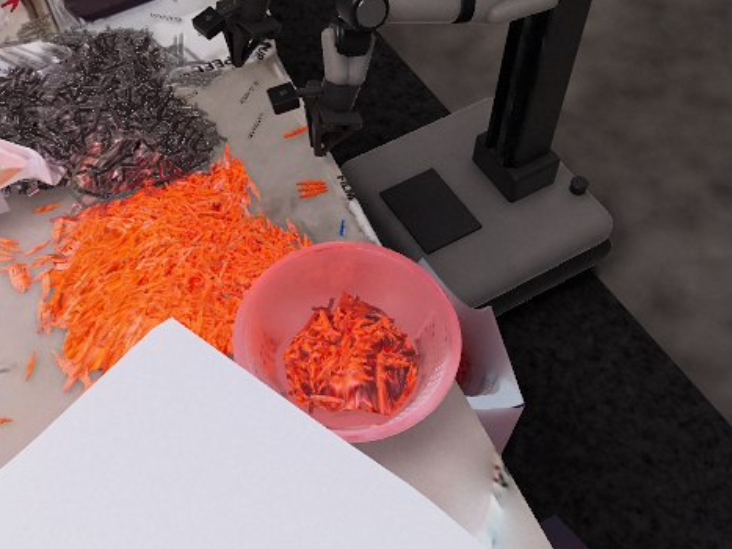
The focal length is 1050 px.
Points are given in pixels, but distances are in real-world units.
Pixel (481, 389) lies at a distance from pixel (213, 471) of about three feet.
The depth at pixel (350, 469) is three feet.
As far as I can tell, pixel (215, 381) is three feet from the camera.
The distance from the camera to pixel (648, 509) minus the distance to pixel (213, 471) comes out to four feet.
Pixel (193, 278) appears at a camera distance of five feet.
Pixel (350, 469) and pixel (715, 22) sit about eight feet from each other.
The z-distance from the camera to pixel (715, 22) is ten feet.
